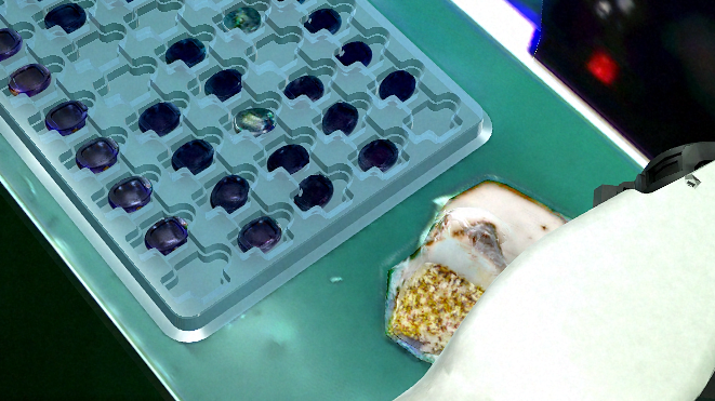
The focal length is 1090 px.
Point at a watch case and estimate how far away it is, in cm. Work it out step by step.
Pixel: (38, 78)
Endpoints: (9, 90), (49, 70)
Size in pixels = sqrt((49 - 9)^2 + (90 - 70)^2) = 45 px
True size: about 3.2 cm
Distance from the camera = focal length * true size / size in pixels = 1090 * 3.2 / 45 = 77.5 cm
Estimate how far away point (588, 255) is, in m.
0.45
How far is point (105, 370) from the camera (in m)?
1.53
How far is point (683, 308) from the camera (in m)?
0.44
